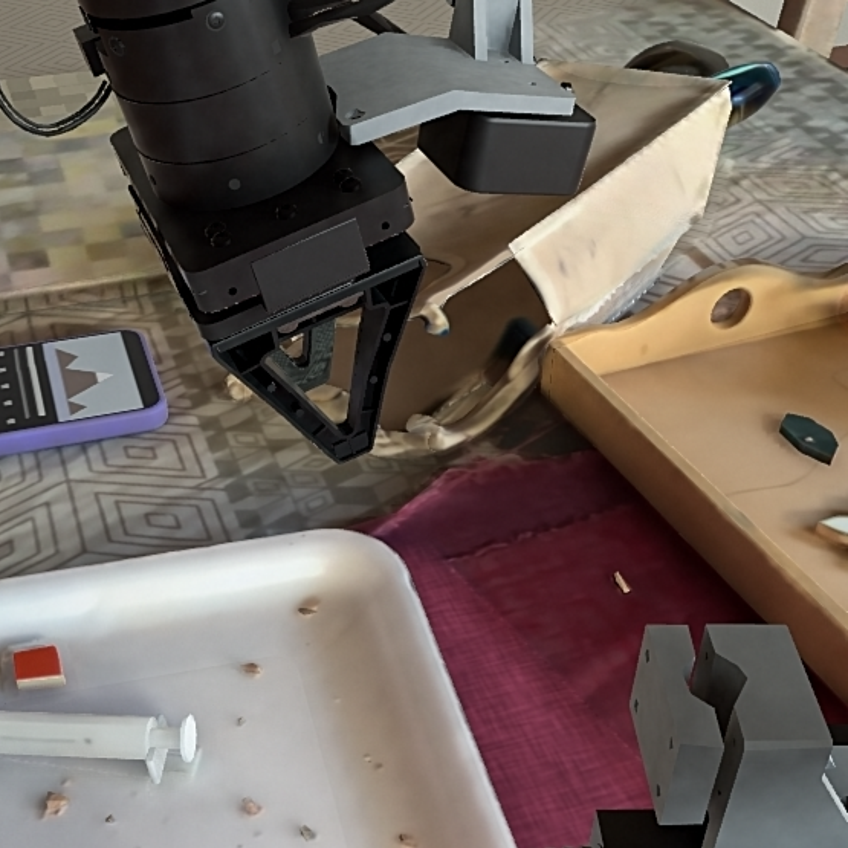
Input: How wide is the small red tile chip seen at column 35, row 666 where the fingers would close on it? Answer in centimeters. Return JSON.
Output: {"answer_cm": 1.5}
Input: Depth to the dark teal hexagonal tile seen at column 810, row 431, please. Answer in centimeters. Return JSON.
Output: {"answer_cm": 56.2}
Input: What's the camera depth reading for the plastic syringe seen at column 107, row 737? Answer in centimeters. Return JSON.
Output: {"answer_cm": 41.1}
